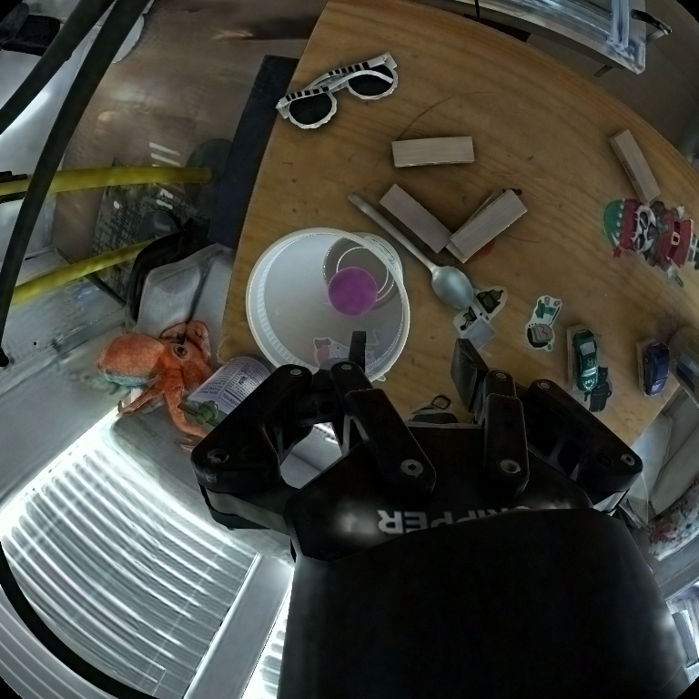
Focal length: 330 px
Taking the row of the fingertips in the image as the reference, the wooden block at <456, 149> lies above it.
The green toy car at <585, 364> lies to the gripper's right.
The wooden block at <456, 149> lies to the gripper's right.
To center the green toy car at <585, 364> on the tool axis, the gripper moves 21.3 cm to the right and 6.4 cm down.
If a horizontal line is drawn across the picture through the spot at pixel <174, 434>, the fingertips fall above it.
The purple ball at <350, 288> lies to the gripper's left.
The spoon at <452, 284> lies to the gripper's right.
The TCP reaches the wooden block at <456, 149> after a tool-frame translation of 6.0 cm to the right, 13.0 cm up and 15.7 cm forward.
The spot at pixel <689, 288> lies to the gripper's right.
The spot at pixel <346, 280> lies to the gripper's left.
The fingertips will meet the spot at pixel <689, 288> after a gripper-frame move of 37.5 cm to the right, 3.6 cm up and 11.3 cm forward.
